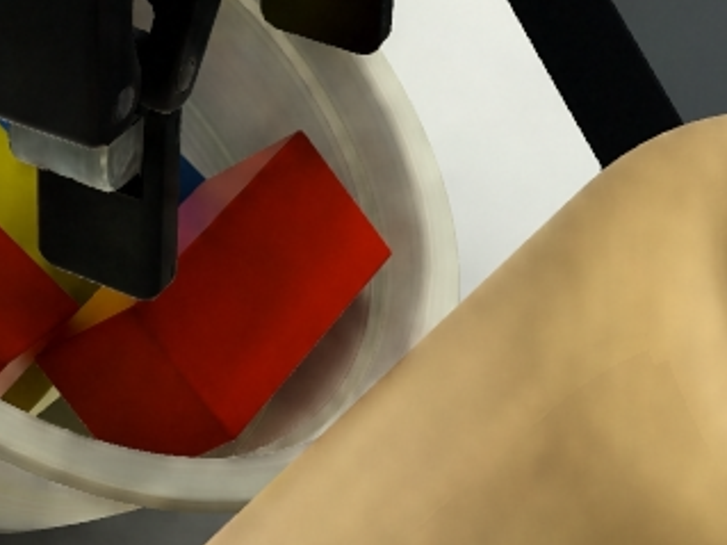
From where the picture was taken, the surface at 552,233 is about 34.8 centimeters away.
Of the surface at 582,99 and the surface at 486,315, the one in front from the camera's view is the surface at 486,315.
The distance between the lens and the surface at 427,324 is 53.2 centimeters.
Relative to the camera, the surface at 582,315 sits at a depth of 33.2 centimeters.
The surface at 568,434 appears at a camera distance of 32.8 centimeters.
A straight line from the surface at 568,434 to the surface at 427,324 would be 20.5 centimeters long.
